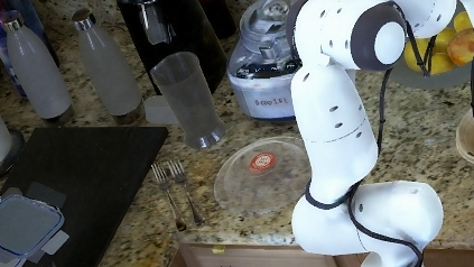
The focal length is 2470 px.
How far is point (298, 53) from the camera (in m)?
3.96
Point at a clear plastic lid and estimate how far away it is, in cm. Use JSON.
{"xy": [287, 164], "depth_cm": 481.3}
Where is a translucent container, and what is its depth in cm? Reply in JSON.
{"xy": [17, 239], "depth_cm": 491.0}
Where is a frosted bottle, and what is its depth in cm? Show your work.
Position in the image: (38, 91)
Opposite edges: (17, 77), (53, 59)
Span in pixels = sqrt((53 - 17)^2 + (77 - 59)^2) = 40 px
Physical span ≈ 8.3 cm
Distance = focal length * physical span / span in pixels = 2470 * 8.3 / 40 = 512.5 cm
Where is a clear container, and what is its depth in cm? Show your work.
Position in the image: (191, 81)
Opposite edges: (169, 56), (213, 144)
Span in pixels = sqrt((213 - 169)^2 + (144 - 56)^2) = 98 px
Physical span ≈ 20.0 cm
Distance = focal length * physical span / span in pixels = 2470 * 20.0 / 98 = 504.1 cm
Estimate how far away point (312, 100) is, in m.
3.90
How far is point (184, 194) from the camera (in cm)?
490.0
